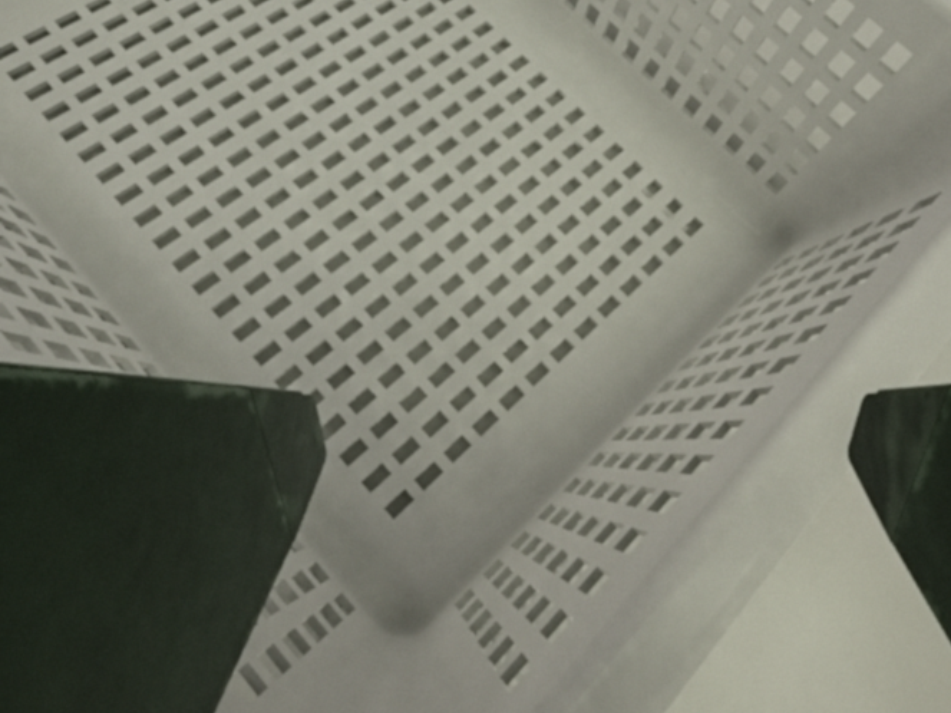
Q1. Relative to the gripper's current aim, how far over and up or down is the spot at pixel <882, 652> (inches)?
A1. Right 4.2 in and down 6.7 in

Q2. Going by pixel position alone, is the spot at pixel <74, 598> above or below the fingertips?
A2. Below

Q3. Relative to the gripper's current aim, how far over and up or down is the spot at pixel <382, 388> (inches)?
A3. Left 2.4 in and down 3.7 in

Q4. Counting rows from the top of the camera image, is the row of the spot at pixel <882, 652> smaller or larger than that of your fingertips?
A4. Larger

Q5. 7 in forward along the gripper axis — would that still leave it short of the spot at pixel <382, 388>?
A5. No

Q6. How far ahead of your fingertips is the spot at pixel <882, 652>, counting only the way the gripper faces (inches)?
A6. 2.5 in

